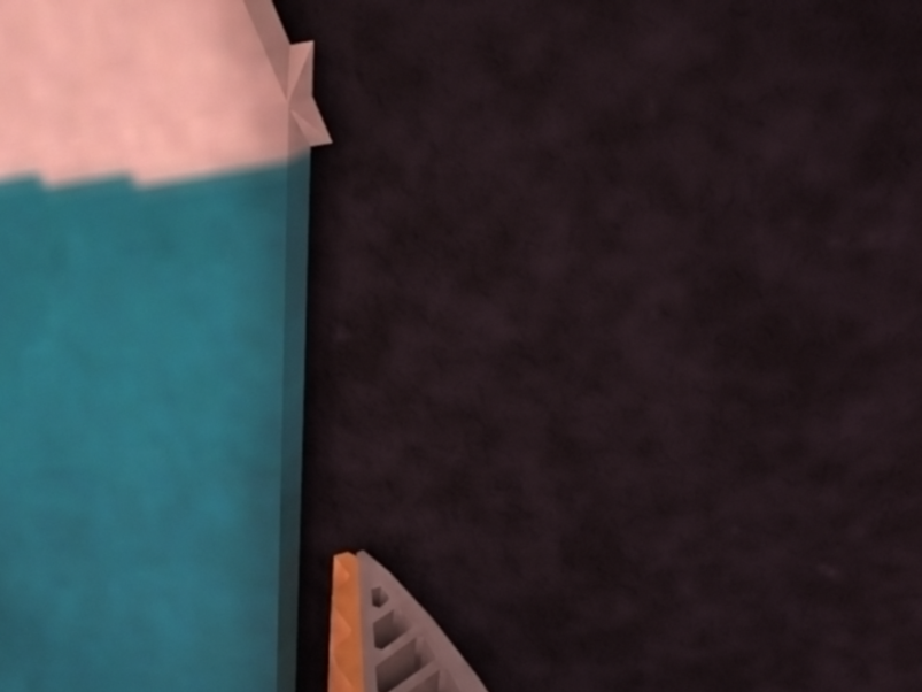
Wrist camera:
Which way is point (462,486), left or right of the gripper jaws?
=> right
I'm aiming for point (291,69): left or right from here?
=> right
Under 80 mm from my fingertips to point (64,54)? (Y/N)
=> Y
